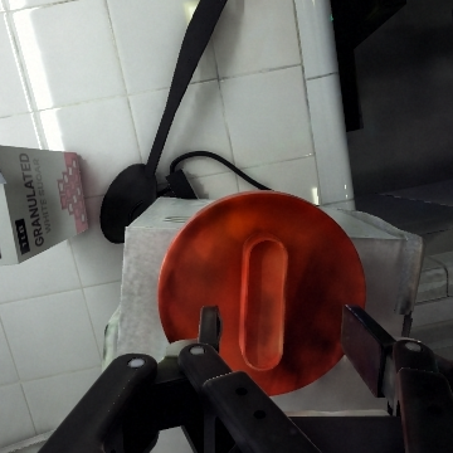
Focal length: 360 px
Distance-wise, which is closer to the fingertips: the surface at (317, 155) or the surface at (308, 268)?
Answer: the surface at (308, 268)
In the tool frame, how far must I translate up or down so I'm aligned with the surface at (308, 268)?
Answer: 0.5 in up
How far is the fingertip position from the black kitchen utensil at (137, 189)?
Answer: about 12.7 in
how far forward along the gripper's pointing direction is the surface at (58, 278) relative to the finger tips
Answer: about 11.7 in
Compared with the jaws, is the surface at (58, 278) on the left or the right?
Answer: left
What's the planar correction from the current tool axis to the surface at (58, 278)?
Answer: 9.0 in to the left, 3.0 in down
